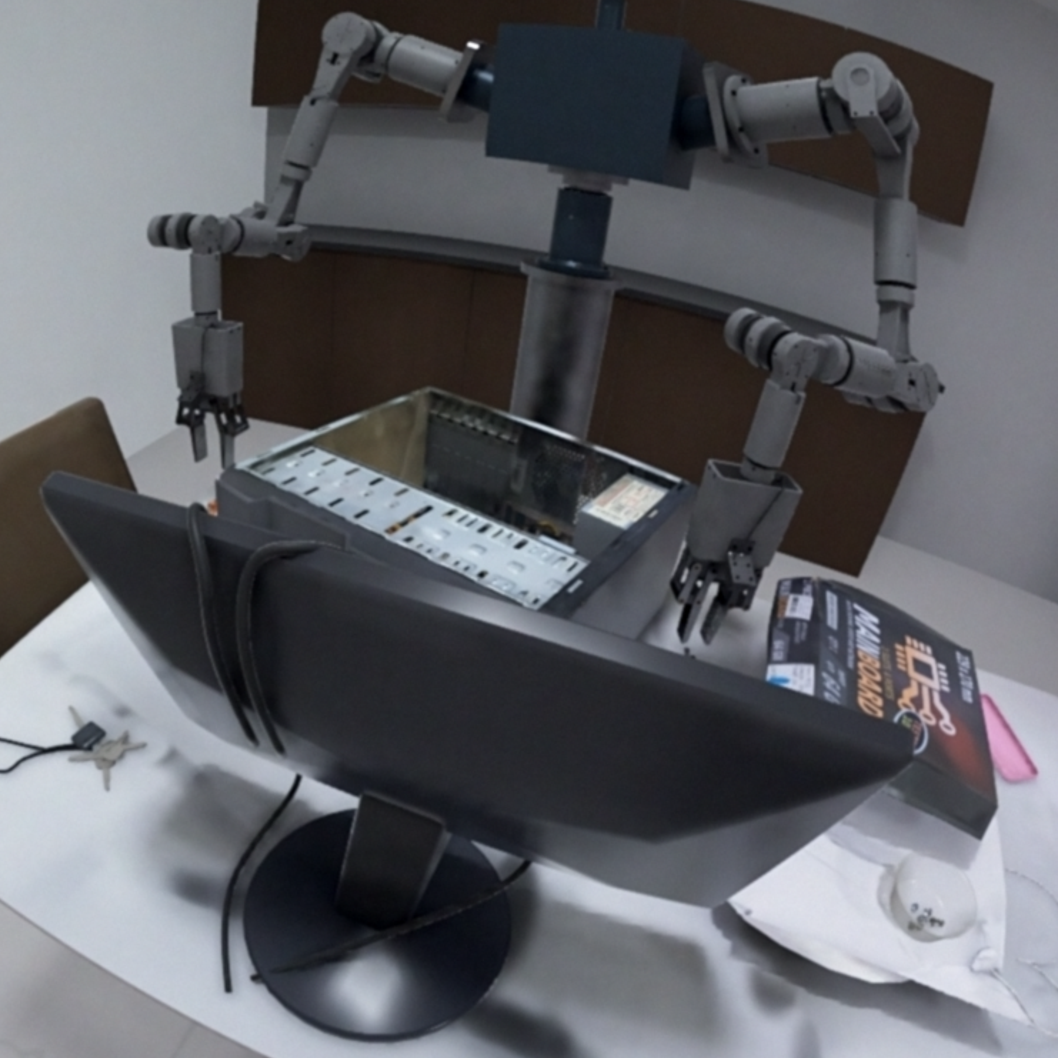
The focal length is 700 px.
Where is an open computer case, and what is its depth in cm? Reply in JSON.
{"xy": [633, 556], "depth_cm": 66.3}
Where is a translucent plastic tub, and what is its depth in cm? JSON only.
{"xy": [934, 871], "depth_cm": 51.9}
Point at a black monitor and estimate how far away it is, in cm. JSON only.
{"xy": [486, 698], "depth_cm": 30.6}
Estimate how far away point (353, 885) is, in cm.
48.4
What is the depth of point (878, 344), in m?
0.72
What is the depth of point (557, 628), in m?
0.28
